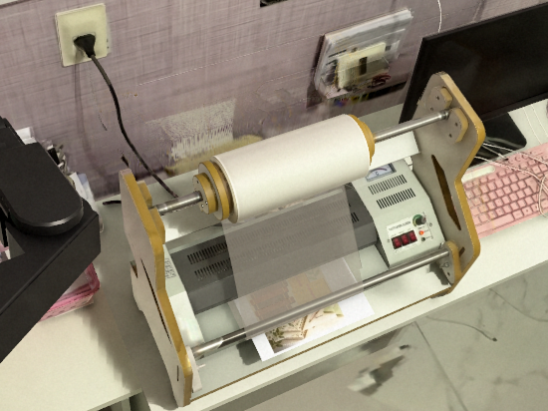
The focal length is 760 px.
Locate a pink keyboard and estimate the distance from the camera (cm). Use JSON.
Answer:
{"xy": [506, 199], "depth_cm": 158.3}

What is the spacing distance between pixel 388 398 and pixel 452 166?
3.541 ft

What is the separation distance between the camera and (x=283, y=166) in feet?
3.476

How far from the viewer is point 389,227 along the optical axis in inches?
51.87

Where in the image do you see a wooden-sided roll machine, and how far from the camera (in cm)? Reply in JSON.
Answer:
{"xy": [455, 138], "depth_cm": 119.3}

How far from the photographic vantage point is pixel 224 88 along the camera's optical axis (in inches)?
61.91

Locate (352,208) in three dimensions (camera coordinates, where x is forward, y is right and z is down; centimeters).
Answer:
(131.8, 13.5, 0.6)

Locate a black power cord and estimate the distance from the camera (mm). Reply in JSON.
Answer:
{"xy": [89, 39], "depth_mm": 1256}

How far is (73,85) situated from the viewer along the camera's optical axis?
53.50 inches

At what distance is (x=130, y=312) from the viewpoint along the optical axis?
1.396 metres

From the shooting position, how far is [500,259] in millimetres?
1543

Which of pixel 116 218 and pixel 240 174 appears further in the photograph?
pixel 116 218

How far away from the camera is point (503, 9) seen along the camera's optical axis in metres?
1.811

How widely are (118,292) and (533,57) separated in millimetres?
938

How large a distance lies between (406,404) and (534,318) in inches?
20.05

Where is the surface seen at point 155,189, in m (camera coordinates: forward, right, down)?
(1.534, -0.236, -0.033)

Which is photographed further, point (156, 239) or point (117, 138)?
point (117, 138)

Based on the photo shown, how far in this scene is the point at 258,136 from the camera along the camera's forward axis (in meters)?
1.796

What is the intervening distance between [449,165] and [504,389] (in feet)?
3.850

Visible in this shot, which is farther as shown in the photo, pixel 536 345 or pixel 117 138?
pixel 536 345
